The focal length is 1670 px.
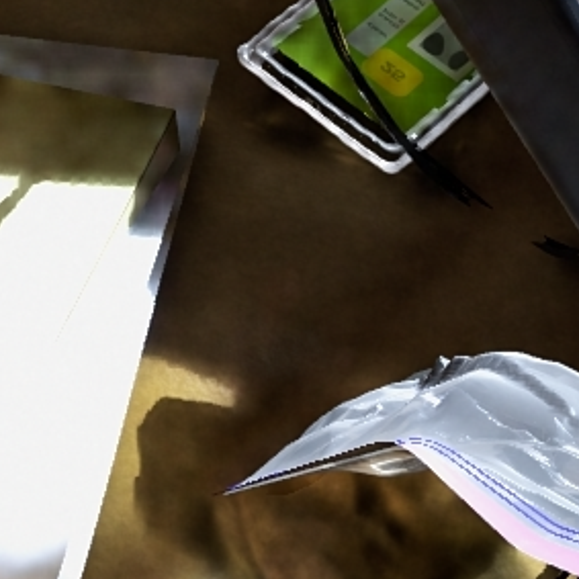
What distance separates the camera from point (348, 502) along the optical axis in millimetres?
638

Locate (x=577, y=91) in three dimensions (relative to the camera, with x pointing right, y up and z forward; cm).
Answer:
(10.5, 7.2, 60.3)

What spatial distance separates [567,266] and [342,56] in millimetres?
131

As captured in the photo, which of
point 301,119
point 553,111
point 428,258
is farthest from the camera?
point 301,119

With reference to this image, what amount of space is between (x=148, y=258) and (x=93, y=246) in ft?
0.071

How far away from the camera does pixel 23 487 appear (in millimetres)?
547

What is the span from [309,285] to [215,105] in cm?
11.3

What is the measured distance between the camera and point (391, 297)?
679 mm

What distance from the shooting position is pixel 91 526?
1.881 ft

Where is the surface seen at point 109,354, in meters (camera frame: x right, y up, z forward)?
(-0.063, -0.023, 0.588)

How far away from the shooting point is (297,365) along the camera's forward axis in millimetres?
647

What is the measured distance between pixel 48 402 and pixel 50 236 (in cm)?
7.4

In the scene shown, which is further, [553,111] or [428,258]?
[428,258]

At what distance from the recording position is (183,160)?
671 millimetres

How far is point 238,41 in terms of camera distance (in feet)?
2.503

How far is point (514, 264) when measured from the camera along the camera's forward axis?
2.307ft

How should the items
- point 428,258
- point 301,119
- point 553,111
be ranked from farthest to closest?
1. point 301,119
2. point 428,258
3. point 553,111

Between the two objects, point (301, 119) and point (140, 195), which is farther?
point (301, 119)

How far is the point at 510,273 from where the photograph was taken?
70.0cm

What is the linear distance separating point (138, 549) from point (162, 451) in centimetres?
3.9

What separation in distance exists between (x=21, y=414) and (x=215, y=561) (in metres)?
0.092

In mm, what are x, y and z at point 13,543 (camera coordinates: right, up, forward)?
(-87, -79, 534)
